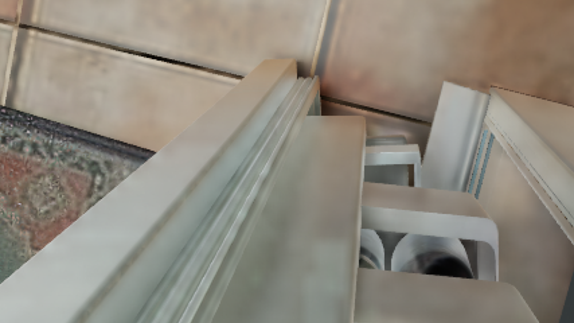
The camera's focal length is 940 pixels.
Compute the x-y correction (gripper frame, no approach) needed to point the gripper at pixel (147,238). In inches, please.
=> It's 2.9 inches left and 3.8 inches down.
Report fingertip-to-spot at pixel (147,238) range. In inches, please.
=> 9.4 inches from the fingertips.
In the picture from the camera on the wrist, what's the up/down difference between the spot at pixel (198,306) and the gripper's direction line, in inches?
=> About 4.3 inches down.
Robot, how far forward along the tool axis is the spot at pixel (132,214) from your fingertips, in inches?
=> Roughly 9.5 inches ahead of the tips.
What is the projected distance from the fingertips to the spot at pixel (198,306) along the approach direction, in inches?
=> Roughly 7.2 inches.
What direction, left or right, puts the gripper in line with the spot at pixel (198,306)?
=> From what I can see, left.
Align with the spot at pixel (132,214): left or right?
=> Pretty sure it's left.
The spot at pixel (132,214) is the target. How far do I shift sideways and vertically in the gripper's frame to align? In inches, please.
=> Shift 3.5 inches left and 4.0 inches down.
